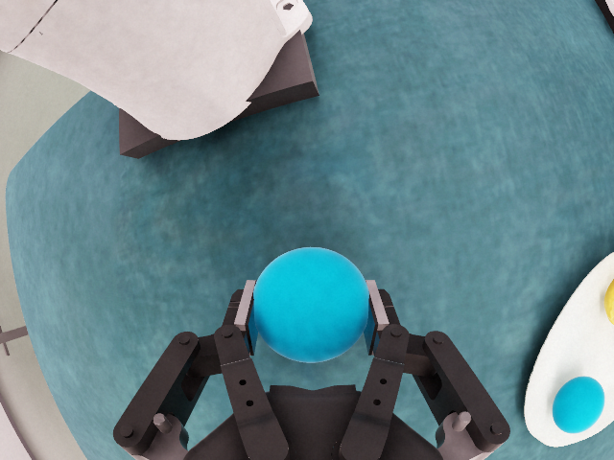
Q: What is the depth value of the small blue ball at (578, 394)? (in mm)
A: 124 millimeters
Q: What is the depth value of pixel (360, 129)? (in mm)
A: 189 millimeters
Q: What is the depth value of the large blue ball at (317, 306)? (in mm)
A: 120 millimeters
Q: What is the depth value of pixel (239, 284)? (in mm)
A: 213 millimeters
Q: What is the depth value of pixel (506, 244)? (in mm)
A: 170 millimeters
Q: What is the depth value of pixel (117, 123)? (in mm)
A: 238 millimeters
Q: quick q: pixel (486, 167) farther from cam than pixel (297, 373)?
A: no
